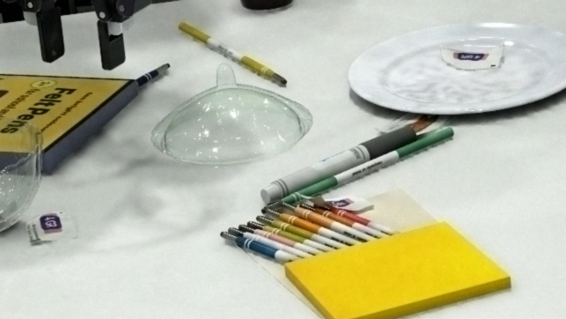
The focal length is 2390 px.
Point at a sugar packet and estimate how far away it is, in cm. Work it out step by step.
Location: (39, 230)
Edges: (26, 230), (74, 223)
Span in the image = sqrt((74 - 26)**2 + (230 - 223)**2) = 49 px
Real span ~ 3.4 cm
Depth = focal length * real span / span in the image = 2390 * 3.4 / 49 = 165.8 cm
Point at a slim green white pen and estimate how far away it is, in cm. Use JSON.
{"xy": [330, 184], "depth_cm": 171.4}
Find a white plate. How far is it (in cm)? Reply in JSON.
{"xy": [385, 77], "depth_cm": 188.5}
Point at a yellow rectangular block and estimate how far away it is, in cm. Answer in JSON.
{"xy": [356, 300], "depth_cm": 153.7}
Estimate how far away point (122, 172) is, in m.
1.782
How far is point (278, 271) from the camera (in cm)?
160.6
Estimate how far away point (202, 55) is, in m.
1.980
